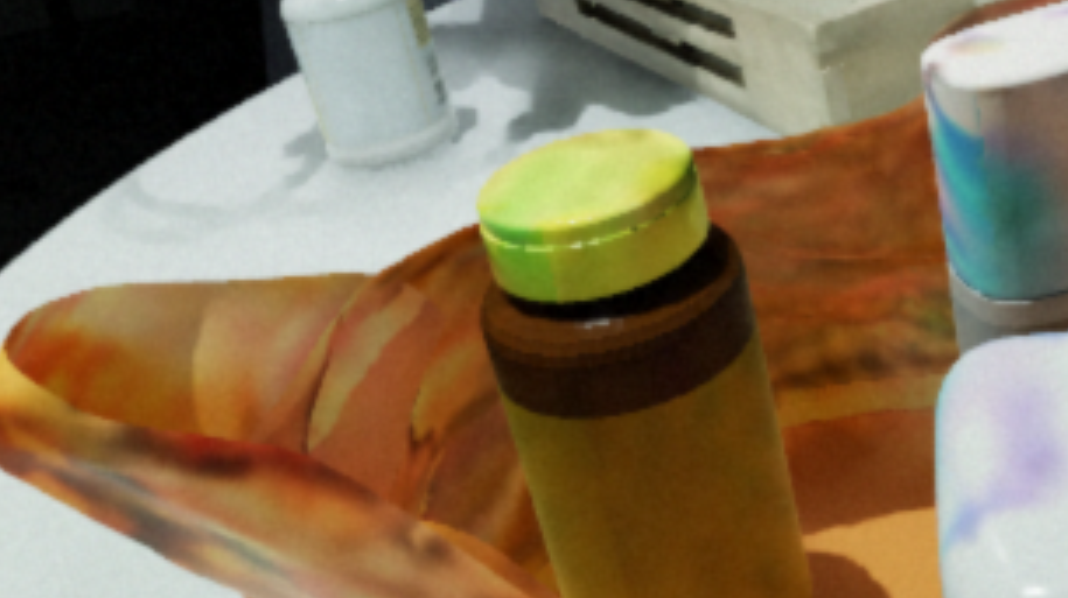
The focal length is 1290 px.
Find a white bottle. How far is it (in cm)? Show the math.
Position in the image: (400, 96)
Edge pixels: (297, 65), (426, 22)
Size in the image = sqrt((426 - 297)**2 + (65 - 22)**2) = 136 px
Physical size ~ 5.6 cm
Distance = focal length * physical size / size in the image = 1290 * 5.6 / 136 = 53.1 cm
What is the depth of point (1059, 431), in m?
0.159
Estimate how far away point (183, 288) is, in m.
0.200
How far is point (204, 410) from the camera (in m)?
0.198
